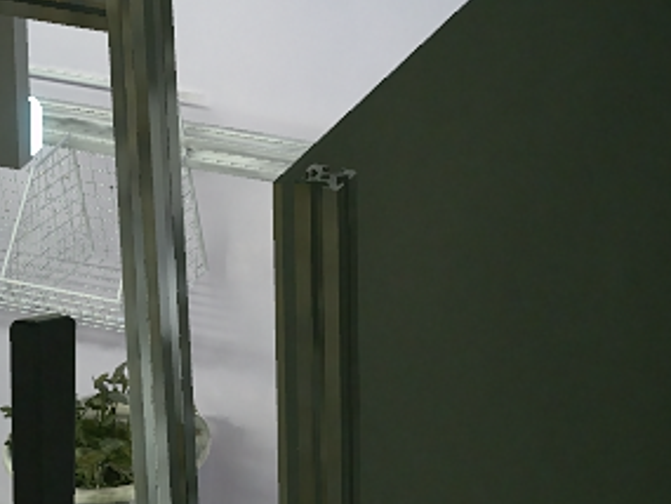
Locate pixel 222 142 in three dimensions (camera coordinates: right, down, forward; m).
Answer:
(-0.094, -0.091, 4.713)

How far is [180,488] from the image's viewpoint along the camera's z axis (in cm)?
361.6

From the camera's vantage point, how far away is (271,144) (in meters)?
4.719

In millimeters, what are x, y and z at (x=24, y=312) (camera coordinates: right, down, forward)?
(-260, 50, 4742)

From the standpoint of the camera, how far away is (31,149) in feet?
11.688

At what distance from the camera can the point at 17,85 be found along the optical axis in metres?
3.528

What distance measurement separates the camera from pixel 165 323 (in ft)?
11.629

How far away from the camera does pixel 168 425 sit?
3.573 metres

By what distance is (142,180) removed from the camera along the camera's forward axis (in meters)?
3.501

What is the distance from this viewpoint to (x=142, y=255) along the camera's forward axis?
3.538m

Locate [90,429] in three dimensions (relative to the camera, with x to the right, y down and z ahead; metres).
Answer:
(-0.204, 0.148, 4.728)

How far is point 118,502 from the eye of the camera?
4.698 meters
